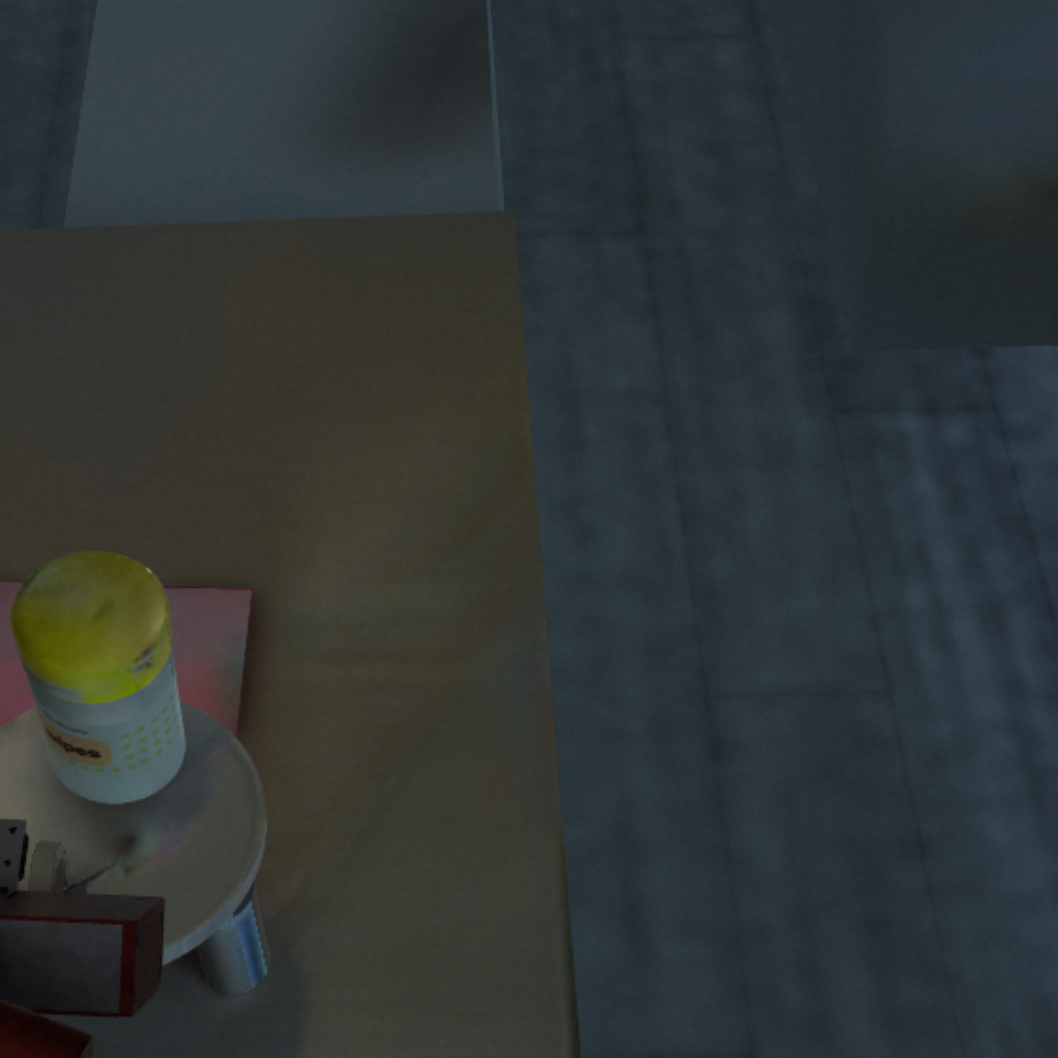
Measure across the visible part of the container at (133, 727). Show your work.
Physical size ≈ 7.6 cm
Edge pixels: (45, 745), (182, 718)
Size in the image = √((182 - 45)² + (745 - 718)²) = 140 px
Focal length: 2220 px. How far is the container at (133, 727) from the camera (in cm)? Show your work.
Distance = focal length × physical size / size in the image = 2220 × 7.6 / 140 = 120.5 cm
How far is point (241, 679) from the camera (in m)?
1.462
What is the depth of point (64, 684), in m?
1.142
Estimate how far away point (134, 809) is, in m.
1.223
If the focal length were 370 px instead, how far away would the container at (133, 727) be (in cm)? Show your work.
Distance = focal length × physical size / size in the image = 370 × 7.6 / 140 = 20.1 cm
